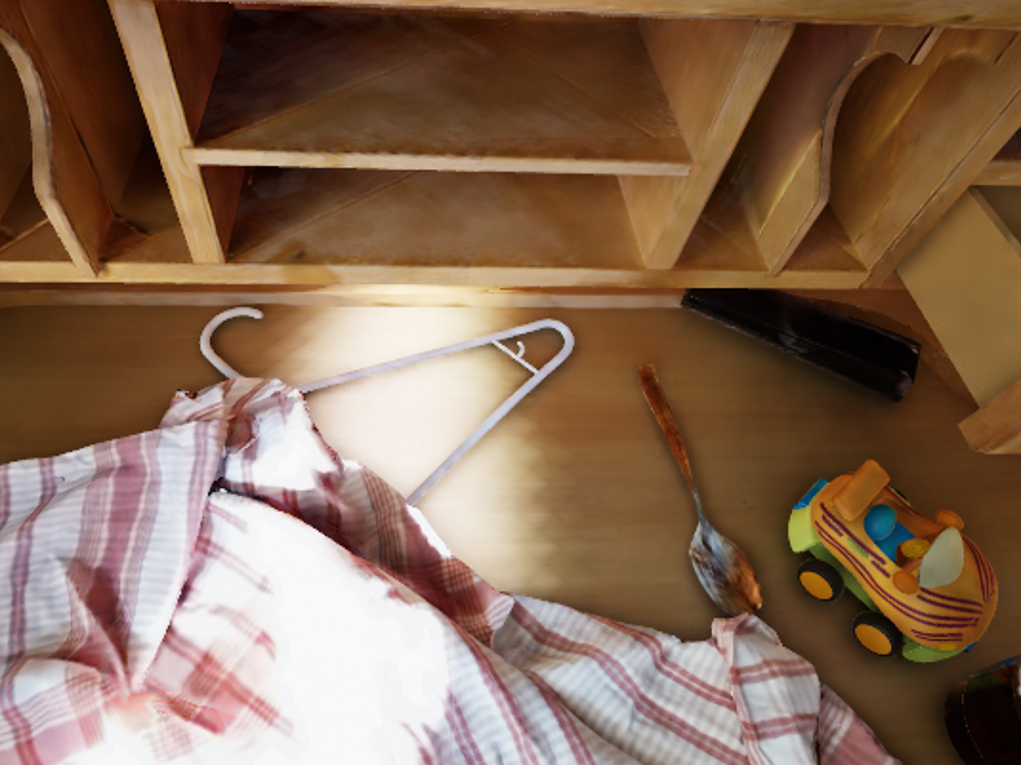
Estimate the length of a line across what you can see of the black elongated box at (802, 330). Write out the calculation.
Actual size ≈ 4.9 cm
Edges: (792, 354), (814, 303)
Size in pixels = √((814 - 792)² + (354 - 303)²) = 56 px
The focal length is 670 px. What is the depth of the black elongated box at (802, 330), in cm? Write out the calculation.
Distance = focal length × actual size / size in pixels = 670 × 4.9 / 56 = 58.6 cm
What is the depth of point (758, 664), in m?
0.400
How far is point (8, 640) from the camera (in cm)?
40.6
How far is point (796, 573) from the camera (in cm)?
45.5
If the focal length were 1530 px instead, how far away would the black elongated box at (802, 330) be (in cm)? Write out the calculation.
Distance = focal length × actual size / size in pixels = 1530 × 4.9 / 56 = 133.9 cm
